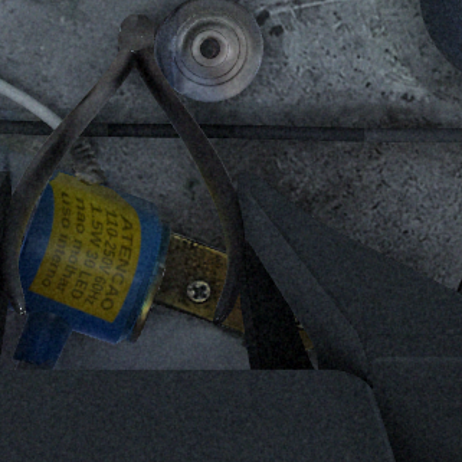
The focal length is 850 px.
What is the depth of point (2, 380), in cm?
8.6
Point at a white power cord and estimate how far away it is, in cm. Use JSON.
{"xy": [48, 115], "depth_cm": 23.9}
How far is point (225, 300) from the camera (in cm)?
14.4
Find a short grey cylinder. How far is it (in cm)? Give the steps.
Position in the image: (199, 81)
Opposite edges: (185, 1), (233, 96)
Span in pixels = √((233 − 185)² + (96 − 1)²) = 106 px
Physical span ≈ 3.0 cm
Distance from the camera = focal length × physical span / span in pixels = 850 × 3.0 / 106 = 24.1 cm
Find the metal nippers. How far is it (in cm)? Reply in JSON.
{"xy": [128, 36], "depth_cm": 21.4}
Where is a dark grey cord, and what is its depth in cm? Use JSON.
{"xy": [444, 137], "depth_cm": 23.5}
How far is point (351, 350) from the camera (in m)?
0.095
